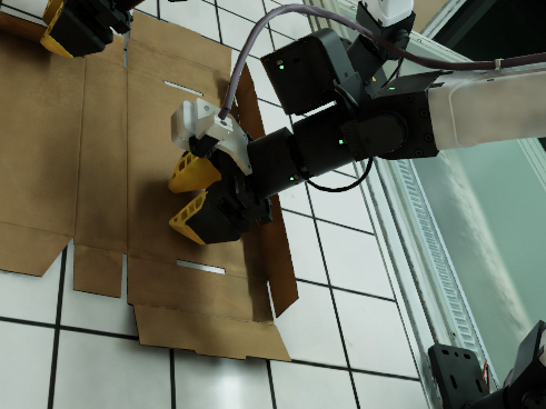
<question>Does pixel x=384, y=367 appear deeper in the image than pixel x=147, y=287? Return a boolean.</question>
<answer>True</answer>
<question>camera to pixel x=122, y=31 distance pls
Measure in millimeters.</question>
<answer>637</answer>
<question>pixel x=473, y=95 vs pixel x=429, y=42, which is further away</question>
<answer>pixel x=429, y=42</answer>
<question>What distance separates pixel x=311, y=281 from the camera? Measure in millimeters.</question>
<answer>691</answer>
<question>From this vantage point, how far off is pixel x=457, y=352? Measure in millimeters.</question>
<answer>717</answer>
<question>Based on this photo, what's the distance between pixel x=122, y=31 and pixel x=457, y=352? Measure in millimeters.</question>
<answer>517</answer>
